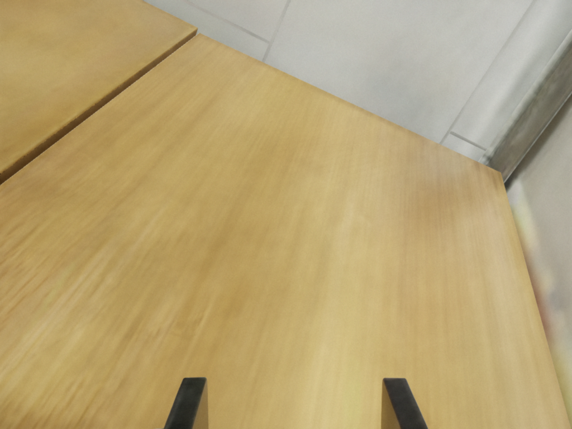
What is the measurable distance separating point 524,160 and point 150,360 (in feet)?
2.045

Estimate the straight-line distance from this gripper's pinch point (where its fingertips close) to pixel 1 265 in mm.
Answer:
249

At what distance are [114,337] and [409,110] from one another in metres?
0.670

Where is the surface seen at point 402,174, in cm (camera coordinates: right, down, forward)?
(13.5, -4.7, 68.5)

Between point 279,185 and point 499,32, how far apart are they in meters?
0.465

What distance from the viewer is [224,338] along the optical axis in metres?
0.381

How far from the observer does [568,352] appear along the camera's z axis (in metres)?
0.513

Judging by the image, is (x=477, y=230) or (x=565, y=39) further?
(x=565, y=39)

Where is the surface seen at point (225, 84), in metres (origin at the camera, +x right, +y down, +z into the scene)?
(-0.071, -0.152, 0.693)

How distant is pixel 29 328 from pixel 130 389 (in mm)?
67

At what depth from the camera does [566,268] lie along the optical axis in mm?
577

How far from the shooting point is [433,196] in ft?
2.195

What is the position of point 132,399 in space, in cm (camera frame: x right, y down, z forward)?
(-8.4, 10.1, 32.1)

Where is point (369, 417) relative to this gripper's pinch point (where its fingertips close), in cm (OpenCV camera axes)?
(5.1, 7.1, 19.1)

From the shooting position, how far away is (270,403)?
354mm

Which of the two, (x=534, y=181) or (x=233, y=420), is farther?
(x=534, y=181)

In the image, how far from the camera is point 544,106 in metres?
0.804

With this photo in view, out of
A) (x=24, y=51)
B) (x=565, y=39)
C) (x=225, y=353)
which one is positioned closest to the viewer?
(x=225, y=353)

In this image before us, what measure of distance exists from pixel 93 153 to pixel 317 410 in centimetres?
27.5

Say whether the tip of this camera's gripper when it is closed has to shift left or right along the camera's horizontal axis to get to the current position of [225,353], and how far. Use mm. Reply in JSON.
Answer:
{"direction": "left", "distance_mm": 40}

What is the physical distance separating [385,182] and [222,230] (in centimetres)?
24.6

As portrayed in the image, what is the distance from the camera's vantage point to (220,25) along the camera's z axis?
89.6 cm

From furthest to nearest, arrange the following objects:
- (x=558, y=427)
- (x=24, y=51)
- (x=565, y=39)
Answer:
(x=565, y=39) → (x=24, y=51) → (x=558, y=427)

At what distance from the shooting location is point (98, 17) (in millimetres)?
690

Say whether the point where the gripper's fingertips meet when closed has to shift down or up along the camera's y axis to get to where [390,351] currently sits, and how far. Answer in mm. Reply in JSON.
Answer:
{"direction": "down", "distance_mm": 42}

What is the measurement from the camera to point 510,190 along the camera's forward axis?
0.796 metres

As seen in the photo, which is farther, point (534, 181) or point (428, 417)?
point (534, 181)
